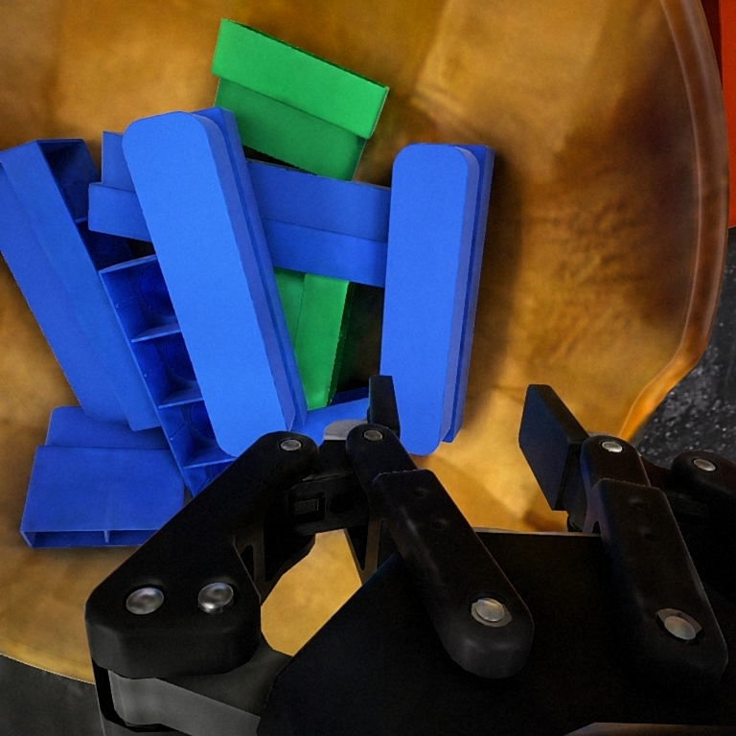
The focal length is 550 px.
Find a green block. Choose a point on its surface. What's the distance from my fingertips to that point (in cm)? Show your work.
Where the fingertips would meet: at (455, 404), depth ≈ 17.4 cm
Green block: at (272, 86), depth ≈ 20.2 cm
Ahead = object depth - fingertip depth = 20.2 - 17.4 = 2.8 cm
Right of the fingertips ≈ -6.3 cm
Down from the fingertips ≈ -11.5 cm
Straight-line distance = √(ahead² + right² + down²) = √(2.8² + (-6.3)² + (-11.5)²) = 13.4 cm
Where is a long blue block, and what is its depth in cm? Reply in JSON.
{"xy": [187, 168], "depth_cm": 17.7}
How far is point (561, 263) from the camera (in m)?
0.22
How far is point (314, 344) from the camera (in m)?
0.24
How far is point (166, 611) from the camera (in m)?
0.08
